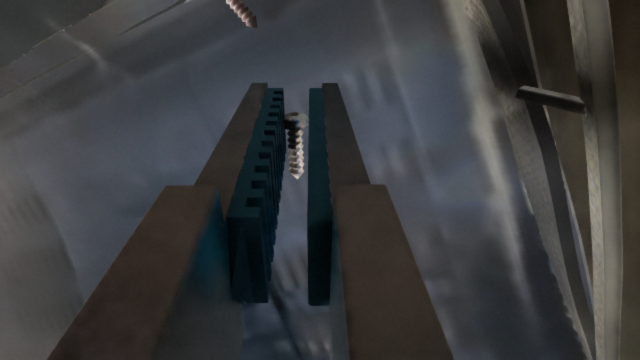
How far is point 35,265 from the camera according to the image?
17.1 cm

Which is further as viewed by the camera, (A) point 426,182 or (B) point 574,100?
(A) point 426,182

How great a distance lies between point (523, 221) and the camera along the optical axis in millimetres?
96

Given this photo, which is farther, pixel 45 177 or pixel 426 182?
pixel 45 177

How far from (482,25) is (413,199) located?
0.163ft

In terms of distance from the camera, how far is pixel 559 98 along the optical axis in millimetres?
64

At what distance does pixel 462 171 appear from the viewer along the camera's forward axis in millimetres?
100

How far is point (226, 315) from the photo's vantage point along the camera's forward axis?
1.69 inches

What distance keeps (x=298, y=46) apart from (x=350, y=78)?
0.019 metres

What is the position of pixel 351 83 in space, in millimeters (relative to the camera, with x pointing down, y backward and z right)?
(-29, -107, 9)

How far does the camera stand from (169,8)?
0.115m

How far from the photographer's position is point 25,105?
14.8 centimetres

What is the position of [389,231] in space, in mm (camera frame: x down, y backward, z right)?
(5, -33, 6)

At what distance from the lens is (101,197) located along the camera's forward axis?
0.490 ft

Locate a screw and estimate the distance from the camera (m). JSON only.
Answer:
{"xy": [296, 151], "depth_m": 0.089}

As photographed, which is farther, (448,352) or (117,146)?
(117,146)

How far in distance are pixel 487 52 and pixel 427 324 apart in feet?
0.252

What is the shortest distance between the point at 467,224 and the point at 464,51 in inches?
1.85
